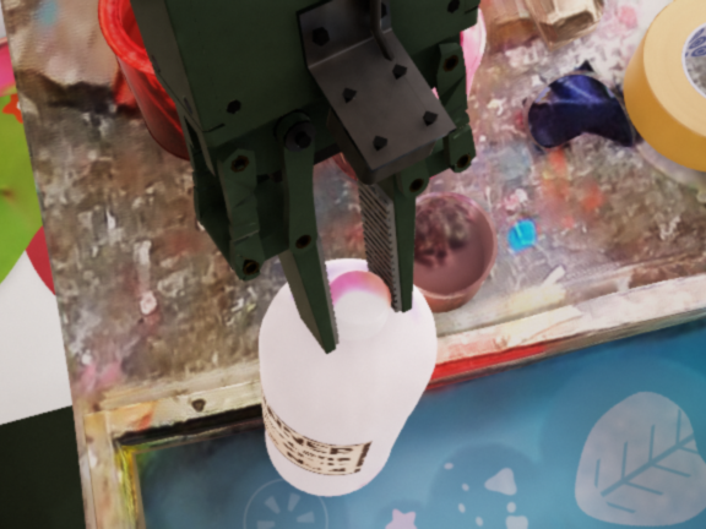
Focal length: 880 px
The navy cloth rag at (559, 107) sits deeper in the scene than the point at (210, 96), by 48cm.
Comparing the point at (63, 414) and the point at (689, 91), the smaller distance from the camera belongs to the point at (689, 91).
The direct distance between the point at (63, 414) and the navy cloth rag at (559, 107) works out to 61cm.
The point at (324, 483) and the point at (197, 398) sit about 13cm from each other.
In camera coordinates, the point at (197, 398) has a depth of 61cm.
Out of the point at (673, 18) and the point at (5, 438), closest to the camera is the point at (673, 18).
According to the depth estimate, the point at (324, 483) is 52cm from the camera.
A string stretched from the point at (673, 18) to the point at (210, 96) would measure 57cm.
